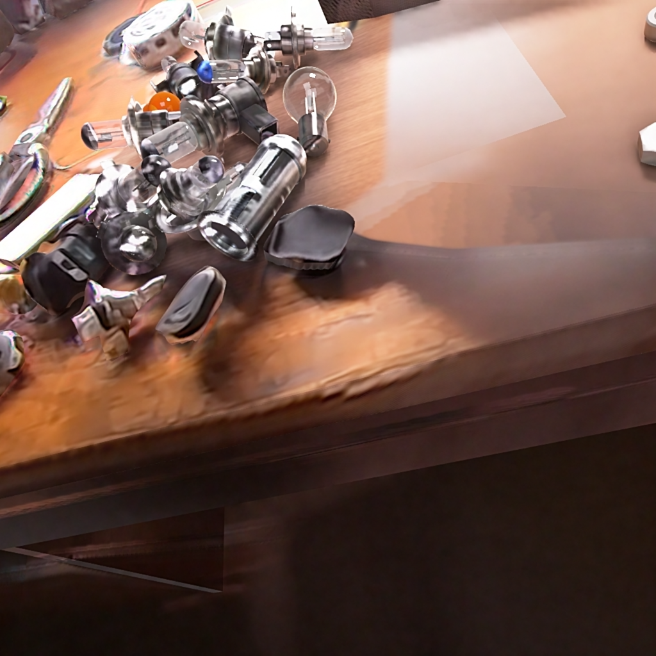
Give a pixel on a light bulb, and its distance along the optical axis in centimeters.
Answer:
[182, 196], 21.6 centimeters

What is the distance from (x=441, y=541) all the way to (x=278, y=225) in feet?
2.572

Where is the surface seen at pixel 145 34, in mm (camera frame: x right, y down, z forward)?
(-146, -236, 389)

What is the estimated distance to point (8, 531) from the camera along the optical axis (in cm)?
34.5

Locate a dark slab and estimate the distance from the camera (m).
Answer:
[296,236], 0.205 m

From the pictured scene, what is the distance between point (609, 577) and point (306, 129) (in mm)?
814

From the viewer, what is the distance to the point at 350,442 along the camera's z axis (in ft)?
0.854

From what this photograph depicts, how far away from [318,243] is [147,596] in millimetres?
1021

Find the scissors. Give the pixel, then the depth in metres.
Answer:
[36, 124], 0.406 metres

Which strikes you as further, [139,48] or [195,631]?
[195,631]

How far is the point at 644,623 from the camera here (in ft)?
2.279

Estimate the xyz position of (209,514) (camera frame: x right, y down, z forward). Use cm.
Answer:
(-23.3, 36.6, 95.4)

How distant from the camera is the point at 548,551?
2.561 ft

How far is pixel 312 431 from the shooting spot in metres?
0.245

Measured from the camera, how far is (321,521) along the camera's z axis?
36.64 inches

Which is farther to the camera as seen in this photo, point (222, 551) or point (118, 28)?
point (222, 551)

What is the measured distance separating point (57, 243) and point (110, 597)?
0.992m

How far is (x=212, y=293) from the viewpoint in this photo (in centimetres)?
19.5

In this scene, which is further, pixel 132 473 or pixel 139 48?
pixel 139 48

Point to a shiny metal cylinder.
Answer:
[287, 163]

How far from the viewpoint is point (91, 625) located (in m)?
0.974
